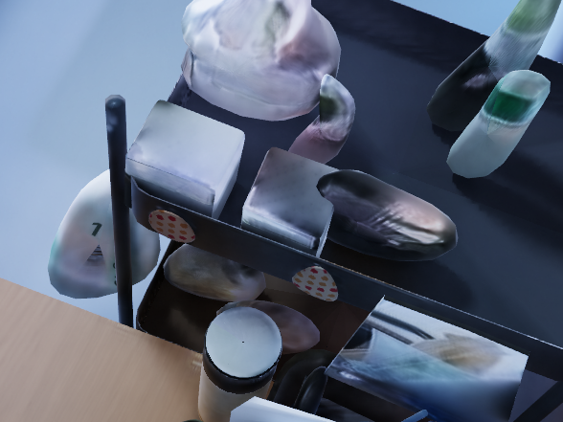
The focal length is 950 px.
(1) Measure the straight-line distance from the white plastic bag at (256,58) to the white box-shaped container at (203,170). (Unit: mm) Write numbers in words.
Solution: one hundred one millimetres
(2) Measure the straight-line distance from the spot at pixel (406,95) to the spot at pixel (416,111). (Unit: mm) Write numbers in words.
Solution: twenty-one millimetres
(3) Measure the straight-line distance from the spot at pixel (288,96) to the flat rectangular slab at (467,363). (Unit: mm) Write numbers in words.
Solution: two hundred seventy millimetres
